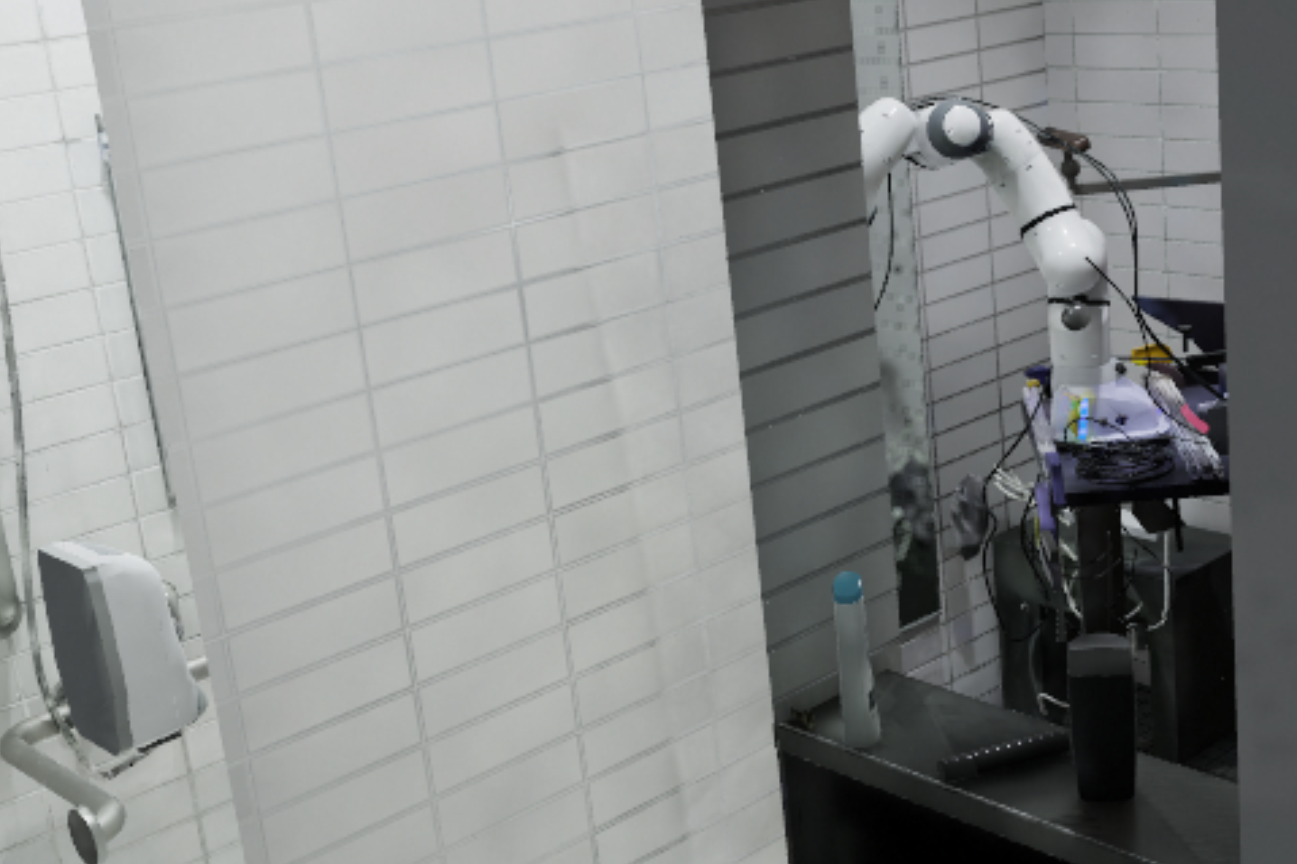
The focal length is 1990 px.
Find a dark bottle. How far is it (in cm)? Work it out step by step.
Pixel: (1095, 675)
Opposite edges: (1098, 634), (1108, 801)
Span in pixels = √((1108 − 1098)² + (801 − 634)²) = 167 px
Physical span ≈ 20.2 cm
Distance from the camera = focal length × physical span / span in pixels = 1990 × 20.2 / 167 = 240.7 cm
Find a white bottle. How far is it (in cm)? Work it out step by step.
Pixel: (854, 635)
Opposite edges: (849, 571), (862, 747)
Span in pixels = √((862 − 849)² + (747 − 571)²) = 176 px
Physical span ≈ 22.6 cm
Distance from the camera = focal length × physical span / span in pixels = 1990 × 22.6 / 176 = 255.5 cm
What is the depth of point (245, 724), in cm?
224.3
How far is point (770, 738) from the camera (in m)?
2.85
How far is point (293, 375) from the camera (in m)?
2.22
